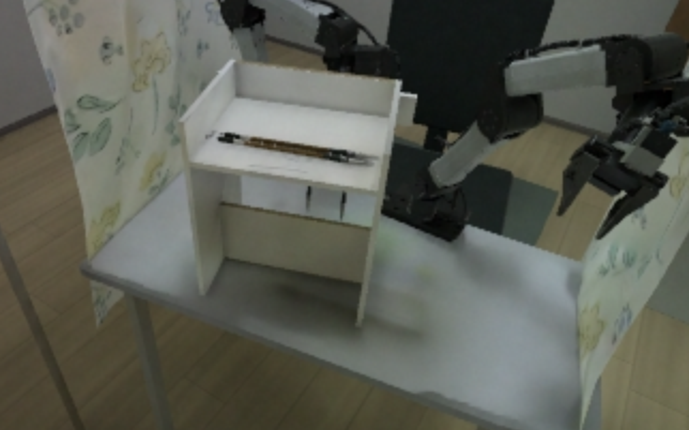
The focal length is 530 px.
Out of the surface at [230, 411] and the surface at [249, 52], which is closer in?
The surface at [249, 52]
Out of the surface at [71, 223] and the white box at [245, 95], which is closer in?
The white box at [245, 95]
Out of the surface at [5, 187] and the surface at [319, 270], which is closer in?
The surface at [319, 270]
Out of the surface at [230, 386] and the surface at [270, 120], which is closer in?
The surface at [270, 120]
